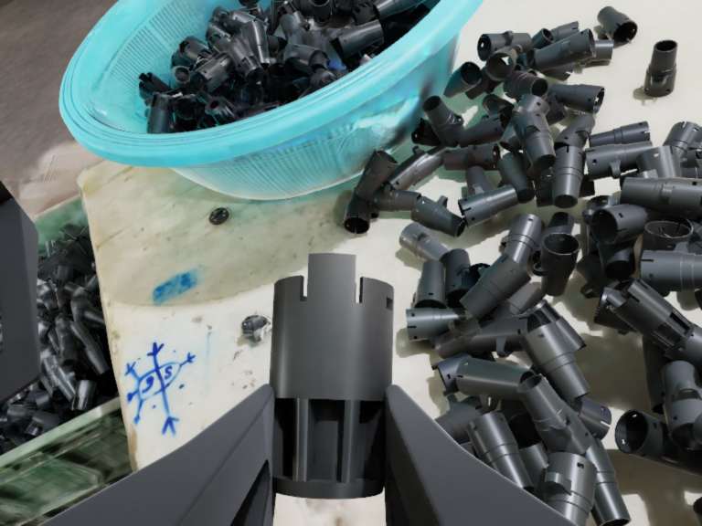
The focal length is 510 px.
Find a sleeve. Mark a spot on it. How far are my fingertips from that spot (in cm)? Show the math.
Where the fingertips would meet: pixel (331, 410), depth ~ 10.2 cm
Sleeve: pixel (582, 95), depth ~ 45.9 cm
Ahead = object depth - fingertip depth = 45.9 - 10.2 = 35.7 cm
Right of the fingertips ~ 21.2 cm
Down from the fingertips ~ -18.0 cm
Distance = sqrt(ahead**2 + right**2 + down**2) = sqrt(35.7**2 + 21.2**2 + (-18.0)**2) = 45.3 cm
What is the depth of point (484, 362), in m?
0.333
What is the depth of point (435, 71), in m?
0.457
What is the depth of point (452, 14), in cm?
38.0
